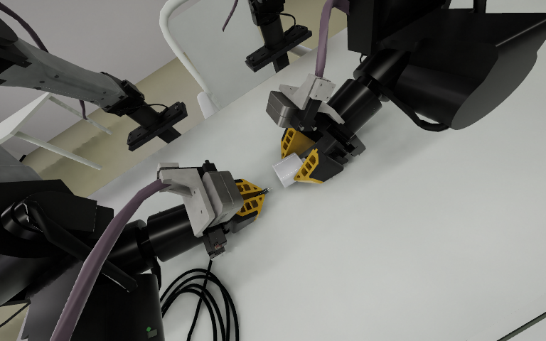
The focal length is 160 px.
Which of these is closer to the viewer: the white charger adapter at pixel (x=287, y=170) or pixel (x=453, y=92)? -> Pixel (x=453, y=92) sits closer.
Which of these is closer to the viewer: pixel (x=197, y=315) or pixel (x=465, y=243)? -> Pixel (x=465, y=243) sits closer.
Which of these is closer to the viewer: pixel (x=220, y=296) or pixel (x=508, y=316)? -> Pixel (x=508, y=316) sits closer.
Which of these is closer to the viewer: pixel (x=42, y=278) or pixel (x=418, y=191)? -> Pixel (x=42, y=278) sits closer.
Measure how far the white charger adapter at pixel (x=287, y=170) and pixel (x=465, y=243) are from each other. Give it in centimetres. -> My estimate is 20.6 centimetres.
